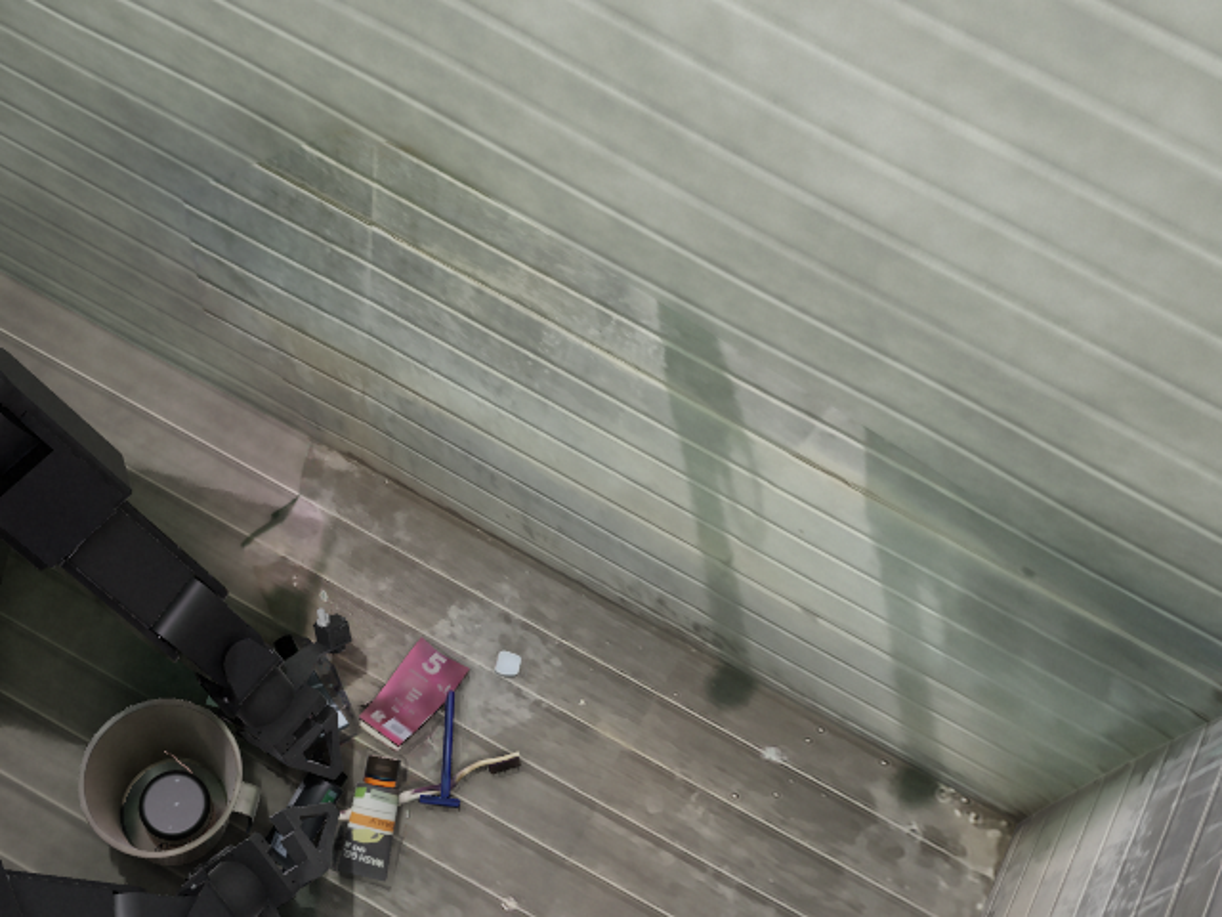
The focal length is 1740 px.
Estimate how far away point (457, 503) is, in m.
1.79
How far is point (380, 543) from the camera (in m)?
1.81
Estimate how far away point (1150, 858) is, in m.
1.37
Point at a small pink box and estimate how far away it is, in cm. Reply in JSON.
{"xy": [388, 719], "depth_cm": 172.5}
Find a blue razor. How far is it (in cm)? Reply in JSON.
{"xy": [445, 772], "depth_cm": 170.7}
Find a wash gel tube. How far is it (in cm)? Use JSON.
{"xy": [373, 805], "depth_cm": 166.3}
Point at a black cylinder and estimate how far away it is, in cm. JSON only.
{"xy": [178, 816], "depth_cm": 159.7}
